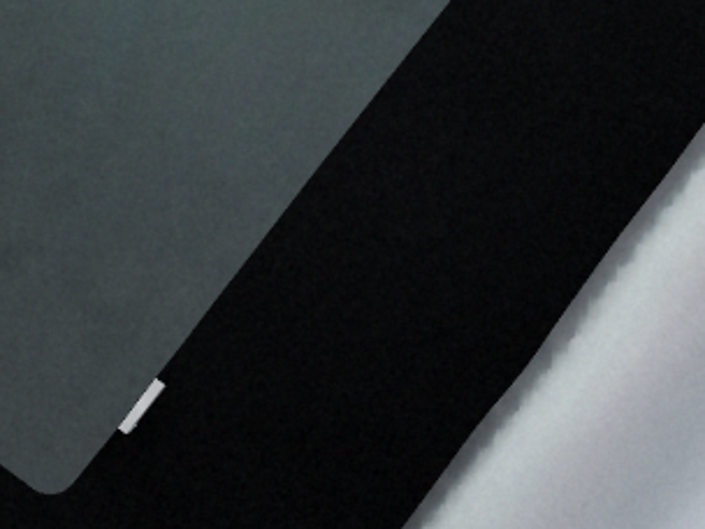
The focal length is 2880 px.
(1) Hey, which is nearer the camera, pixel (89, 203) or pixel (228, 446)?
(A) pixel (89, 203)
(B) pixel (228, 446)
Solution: (A) pixel (89, 203)
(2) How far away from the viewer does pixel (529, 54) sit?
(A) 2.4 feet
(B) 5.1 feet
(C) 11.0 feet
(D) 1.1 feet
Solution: (C) 11.0 feet
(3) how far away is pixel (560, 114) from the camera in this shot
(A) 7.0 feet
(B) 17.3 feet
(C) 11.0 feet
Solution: (C) 11.0 feet
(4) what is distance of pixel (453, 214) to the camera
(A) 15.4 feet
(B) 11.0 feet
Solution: (B) 11.0 feet
